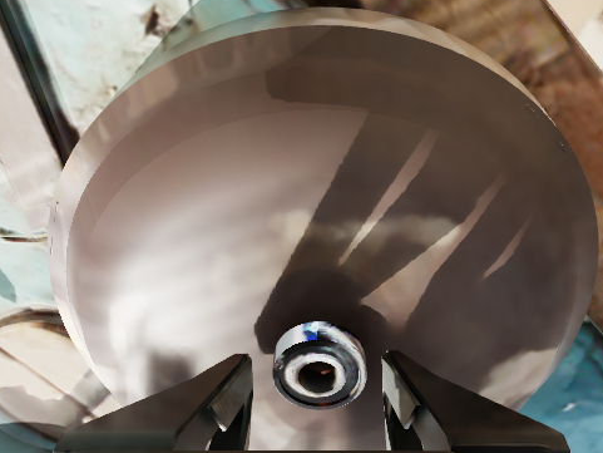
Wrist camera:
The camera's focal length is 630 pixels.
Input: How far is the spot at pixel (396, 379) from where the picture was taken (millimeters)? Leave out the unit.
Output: 147
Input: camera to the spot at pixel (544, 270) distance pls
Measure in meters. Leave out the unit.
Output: 0.184
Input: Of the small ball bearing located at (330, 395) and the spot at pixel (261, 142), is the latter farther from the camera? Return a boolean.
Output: False
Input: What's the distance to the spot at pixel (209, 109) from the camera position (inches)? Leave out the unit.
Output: 6.7
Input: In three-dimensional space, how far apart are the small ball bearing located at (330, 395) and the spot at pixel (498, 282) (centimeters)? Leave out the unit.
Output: 6.1
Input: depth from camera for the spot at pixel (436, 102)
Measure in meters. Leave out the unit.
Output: 0.169
